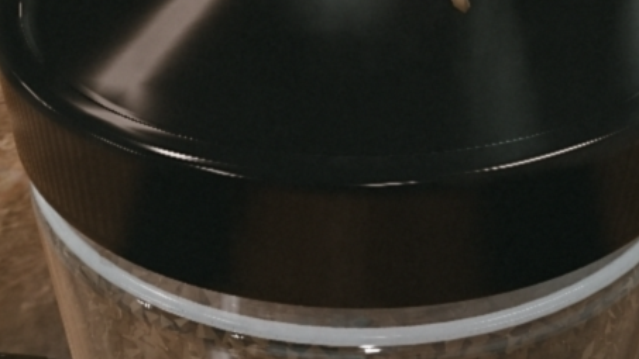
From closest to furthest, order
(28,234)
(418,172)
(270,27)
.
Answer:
1. (418,172)
2. (270,27)
3. (28,234)

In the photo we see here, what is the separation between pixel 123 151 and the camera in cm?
8.2

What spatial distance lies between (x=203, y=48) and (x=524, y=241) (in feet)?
0.126

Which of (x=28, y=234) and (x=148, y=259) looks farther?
(x=28, y=234)

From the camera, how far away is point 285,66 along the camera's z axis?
9.3cm

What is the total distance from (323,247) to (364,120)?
0.042 ft

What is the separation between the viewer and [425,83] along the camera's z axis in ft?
0.296

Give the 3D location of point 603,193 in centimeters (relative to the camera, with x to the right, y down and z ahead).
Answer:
(2.6, 0.1, 8.5)

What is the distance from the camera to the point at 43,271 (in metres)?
0.205

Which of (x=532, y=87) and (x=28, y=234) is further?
(x=28, y=234)

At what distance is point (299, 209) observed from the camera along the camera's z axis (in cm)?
7.9

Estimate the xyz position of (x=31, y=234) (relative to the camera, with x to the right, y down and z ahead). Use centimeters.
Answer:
(-6.8, 1.3, 21.5)

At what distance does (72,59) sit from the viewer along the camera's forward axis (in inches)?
3.76

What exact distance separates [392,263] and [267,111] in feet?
0.061

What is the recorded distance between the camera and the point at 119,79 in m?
0.092

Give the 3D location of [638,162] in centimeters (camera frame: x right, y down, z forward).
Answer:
(2.9, -0.2, 8.5)

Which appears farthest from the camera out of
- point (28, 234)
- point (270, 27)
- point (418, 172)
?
point (28, 234)

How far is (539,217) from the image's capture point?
0.270 ft

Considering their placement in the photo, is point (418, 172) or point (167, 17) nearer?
point (418, 172)

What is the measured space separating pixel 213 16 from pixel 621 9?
0.045 m

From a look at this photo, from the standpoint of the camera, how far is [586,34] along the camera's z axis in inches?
3.85
